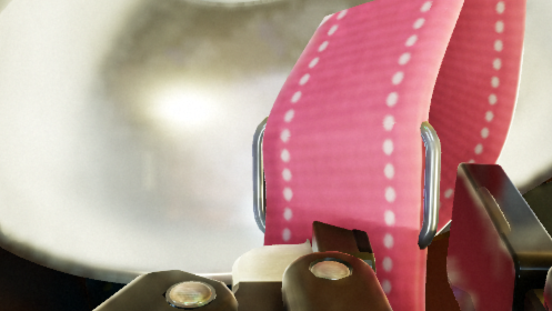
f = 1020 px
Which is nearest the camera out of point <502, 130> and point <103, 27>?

point <502, 130>

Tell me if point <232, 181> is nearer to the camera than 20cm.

no

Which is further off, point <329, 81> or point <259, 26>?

point <259, 26>

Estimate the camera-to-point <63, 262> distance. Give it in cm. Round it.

30cm

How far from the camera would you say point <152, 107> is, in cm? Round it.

34cm

